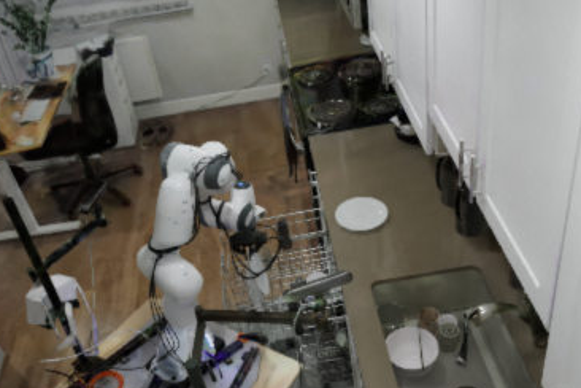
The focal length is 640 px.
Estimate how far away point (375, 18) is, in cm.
253.6
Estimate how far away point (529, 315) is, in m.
1.827
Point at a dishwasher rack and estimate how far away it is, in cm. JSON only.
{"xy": [292, 304], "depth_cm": 238.3}
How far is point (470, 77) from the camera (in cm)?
141.6
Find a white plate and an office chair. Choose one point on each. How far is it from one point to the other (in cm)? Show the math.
White plate: pixel (372, 212), depth ≈ 248.5 cm
Office chair: pixel (92, 135), depth ≈ 398.4 cm
Offset across the image ≈ 160.8 cm
Depth offset = 398.4 − 248.5 = 149.9 cm
Total distance = √(offset across the image² + depth offset²) = √(160.8² + 149.9²) = 219.8 cm
